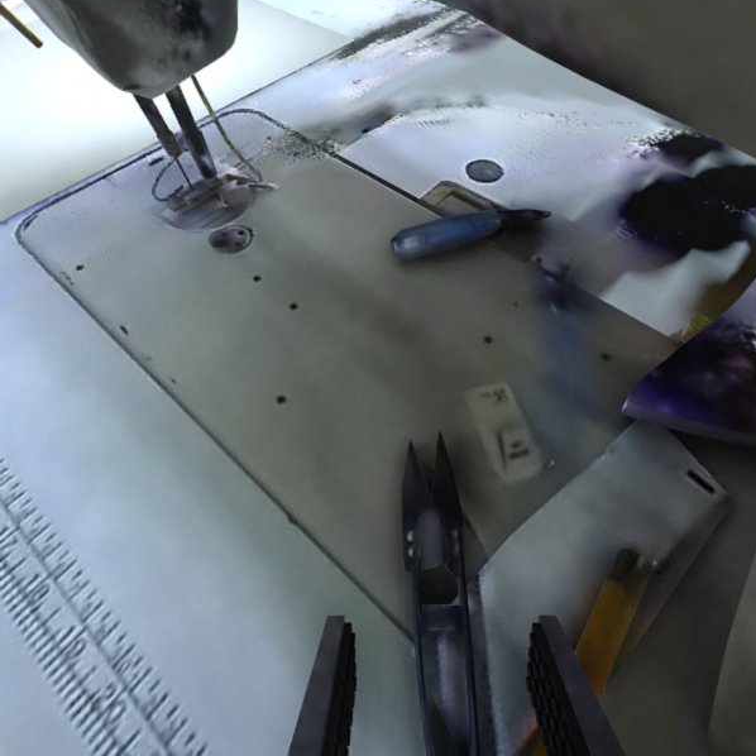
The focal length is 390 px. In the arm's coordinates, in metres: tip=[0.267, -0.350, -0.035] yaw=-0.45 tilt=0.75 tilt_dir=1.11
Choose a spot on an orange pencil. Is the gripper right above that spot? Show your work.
Orange pencil: at (609, 613)
Spot straight below the gripper: (431, 633)
Offset right in the picture ~ 0.058 m
Offset up in the picture ~ 0.006 m
Picture right, in the arm's axes = (cos(yaw), sin(yaw)) = (cos(-0.45), sin(-0.45)) = (0.900, -0.435)
Picture up, in the arm's axes = (-sin(yaw), cos(yaw)) = (0.435, 0.900)
Move = offset right * picture right + offset up * picture up = 0.058 * (0.900, -0.435) + 0.006 * (0.435, 0.900) = (0.055, -0.020) m
Target = tip + move = (0.267, -0.350) + (0.055, -0.020) = (0.322, -0.370) m
Length of the move = sqrt(0.055**2 + (-0.020)**2) = 0.059 m
Lined up (within 0.02 m)? 0.059 >= 0.02, so no
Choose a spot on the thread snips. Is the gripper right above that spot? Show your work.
Thread snips: at (420, 512)
Spot straight below the gripper: (431, 633)
Offset right in the picture ~ -0.004 m
Offset up in the picture ~ 0.038 m
Picture right, in the arm's axes = (cos(yaw), sin(yaw)) = (cos(-0.45), sin(-0.45)) = (0.900, -0.435)
Picture up, in the arm's axes = (-sin(yaw), cos(yaw)) = (0.435, 0.900)
Move = offset right * picture right + offset up * picture up = -0.004 * (0.900, -0.435) + 0.038 * (0.435, 0.900) = (0.013, 0.036) m
Target = tip + move = (0.267, -0.350) + (0.013, 0.036) = (0.280, -0.314) m
Length of the move = sqrt(0.013**2 + 0.036**2) = 0.038 m
Lined up (within 0.02 m)? 0.038 >= 0.02, so no
